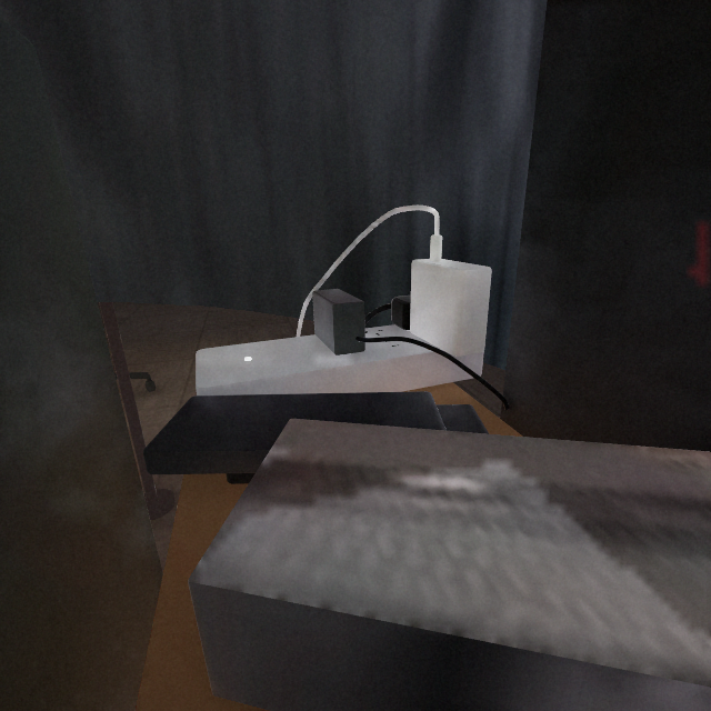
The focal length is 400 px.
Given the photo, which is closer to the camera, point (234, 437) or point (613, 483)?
point (613, 483)

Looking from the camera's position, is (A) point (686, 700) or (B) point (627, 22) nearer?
(A) point (686, 700)

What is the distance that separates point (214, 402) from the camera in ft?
0.78

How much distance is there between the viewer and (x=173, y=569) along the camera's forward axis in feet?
0.52

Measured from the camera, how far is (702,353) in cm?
16.6

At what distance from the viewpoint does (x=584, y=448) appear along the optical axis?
15.3 centimetres

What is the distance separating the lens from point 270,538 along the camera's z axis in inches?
4.45

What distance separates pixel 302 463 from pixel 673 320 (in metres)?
0.17

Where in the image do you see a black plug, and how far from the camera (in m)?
(403, 320), 0.354 m

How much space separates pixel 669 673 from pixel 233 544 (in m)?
0.10

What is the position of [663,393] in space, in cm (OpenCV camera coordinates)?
(14.2, 1.8, 18.4)

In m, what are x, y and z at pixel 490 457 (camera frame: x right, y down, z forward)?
(0.050, 0.038, 0.148)

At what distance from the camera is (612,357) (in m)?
0.21

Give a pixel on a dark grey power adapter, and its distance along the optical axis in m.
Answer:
(341, 330), 0.293 m

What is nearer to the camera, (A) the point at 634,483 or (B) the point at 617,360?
(A) the point at 634,483

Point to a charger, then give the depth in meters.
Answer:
[440,291], 0.295 meters

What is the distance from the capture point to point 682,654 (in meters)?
0.08

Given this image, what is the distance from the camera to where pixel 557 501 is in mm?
125

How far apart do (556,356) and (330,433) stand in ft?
0.53

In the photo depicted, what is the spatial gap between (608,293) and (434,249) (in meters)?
0.14
